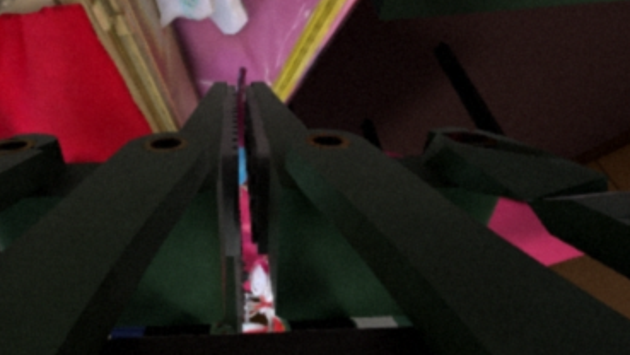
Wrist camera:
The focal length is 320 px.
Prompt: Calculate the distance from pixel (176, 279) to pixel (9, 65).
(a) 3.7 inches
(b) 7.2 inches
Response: (b) 7.2 inches

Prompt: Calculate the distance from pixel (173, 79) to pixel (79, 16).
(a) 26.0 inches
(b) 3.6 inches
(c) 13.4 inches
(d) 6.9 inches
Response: (b) 3.6 inches

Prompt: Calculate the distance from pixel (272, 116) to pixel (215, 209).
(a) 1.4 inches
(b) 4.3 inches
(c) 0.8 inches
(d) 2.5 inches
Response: (a) 1.4 inches

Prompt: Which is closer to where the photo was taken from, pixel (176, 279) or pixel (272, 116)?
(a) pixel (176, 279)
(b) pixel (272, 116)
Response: (a) pixel (176, 279)

